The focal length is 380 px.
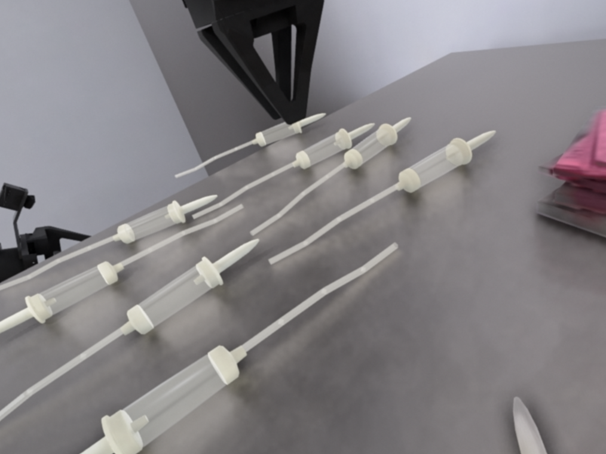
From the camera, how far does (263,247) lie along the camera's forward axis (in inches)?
9.00

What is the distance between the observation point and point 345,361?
0.468 feet

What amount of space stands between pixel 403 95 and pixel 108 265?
332 mm

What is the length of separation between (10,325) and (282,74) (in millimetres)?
234

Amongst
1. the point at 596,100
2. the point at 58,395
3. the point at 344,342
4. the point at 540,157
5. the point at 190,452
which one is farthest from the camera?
the point at 596,100

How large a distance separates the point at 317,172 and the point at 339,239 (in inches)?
4.01

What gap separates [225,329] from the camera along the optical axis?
6.97 inches

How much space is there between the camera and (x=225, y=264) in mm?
205

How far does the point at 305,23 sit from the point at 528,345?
0.688 feet

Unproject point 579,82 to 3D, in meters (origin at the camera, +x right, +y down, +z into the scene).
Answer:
(0.224, -0.117, 0.305)

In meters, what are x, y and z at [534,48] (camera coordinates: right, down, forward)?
(0.262, -0.203, 0.427)

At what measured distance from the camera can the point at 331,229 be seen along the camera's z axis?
22.4 cm

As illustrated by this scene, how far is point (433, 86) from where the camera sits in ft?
1.345

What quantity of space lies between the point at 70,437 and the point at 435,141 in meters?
0.277

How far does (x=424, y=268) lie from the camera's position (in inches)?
6.81

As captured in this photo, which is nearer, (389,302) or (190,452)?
(190,452)

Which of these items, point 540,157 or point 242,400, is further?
point 540,157

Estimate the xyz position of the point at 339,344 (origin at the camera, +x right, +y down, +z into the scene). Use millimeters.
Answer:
(15, 46, 150)

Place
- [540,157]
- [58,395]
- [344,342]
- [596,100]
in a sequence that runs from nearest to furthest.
1. [344,342]
2. [58,395]
3. [540,157]
4. [596,100]

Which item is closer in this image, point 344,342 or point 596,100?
point 344,342

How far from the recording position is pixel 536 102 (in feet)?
0.967

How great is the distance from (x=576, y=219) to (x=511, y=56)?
1.110ft

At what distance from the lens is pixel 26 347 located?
0.211 metres
